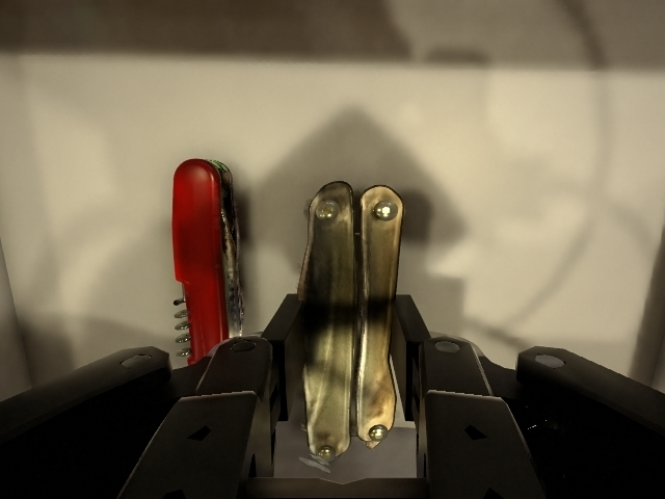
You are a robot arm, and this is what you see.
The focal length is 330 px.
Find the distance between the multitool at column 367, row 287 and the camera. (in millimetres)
105

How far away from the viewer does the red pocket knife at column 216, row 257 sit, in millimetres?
132

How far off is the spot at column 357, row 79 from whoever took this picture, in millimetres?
126

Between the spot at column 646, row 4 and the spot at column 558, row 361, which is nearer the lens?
spot at column 558, row 361

